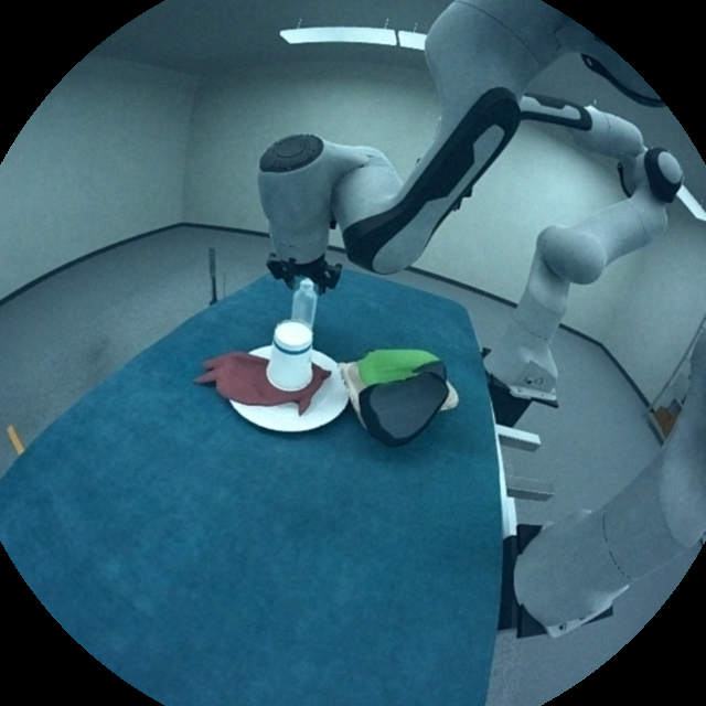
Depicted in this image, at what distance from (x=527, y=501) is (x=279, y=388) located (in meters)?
1.432

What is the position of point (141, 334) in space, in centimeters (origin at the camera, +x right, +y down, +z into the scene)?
(-149.7, -12.9, 155.1)

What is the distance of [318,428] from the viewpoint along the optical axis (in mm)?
389

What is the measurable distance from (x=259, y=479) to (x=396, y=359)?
273mm

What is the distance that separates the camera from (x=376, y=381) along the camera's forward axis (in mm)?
383

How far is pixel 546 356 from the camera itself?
1.727 ft

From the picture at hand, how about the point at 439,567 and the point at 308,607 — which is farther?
the point at 439,567

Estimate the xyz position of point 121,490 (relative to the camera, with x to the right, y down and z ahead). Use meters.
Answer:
(-0.285, 0.169, 0.224)

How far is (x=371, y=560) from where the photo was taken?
0.799 ft

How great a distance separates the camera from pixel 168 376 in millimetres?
397

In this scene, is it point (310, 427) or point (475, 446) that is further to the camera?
point (475, 446)

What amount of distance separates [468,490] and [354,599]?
0.220 metres

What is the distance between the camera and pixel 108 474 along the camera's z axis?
231 millimetres

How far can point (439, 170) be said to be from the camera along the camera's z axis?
19.3 centimetres

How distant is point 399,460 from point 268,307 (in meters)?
0.478

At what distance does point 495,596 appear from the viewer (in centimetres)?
20.6

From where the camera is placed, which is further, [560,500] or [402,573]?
[560,500]

